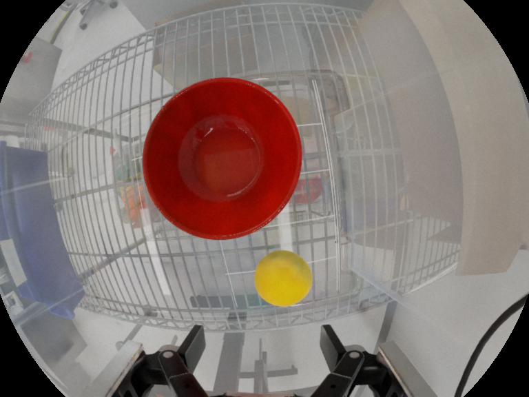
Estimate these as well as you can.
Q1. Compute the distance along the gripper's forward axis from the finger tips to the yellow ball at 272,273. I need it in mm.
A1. 59

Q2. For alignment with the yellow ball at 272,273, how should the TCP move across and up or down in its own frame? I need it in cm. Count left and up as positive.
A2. (-1.0, 3.0)

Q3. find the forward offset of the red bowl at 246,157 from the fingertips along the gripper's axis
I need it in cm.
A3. 8.1

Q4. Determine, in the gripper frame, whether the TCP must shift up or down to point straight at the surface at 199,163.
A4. up

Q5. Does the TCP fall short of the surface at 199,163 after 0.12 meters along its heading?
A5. Nope

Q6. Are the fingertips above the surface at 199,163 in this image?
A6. Nope

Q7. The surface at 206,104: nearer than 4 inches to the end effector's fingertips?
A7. Nope

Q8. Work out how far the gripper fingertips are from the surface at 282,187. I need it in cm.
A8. 12.9

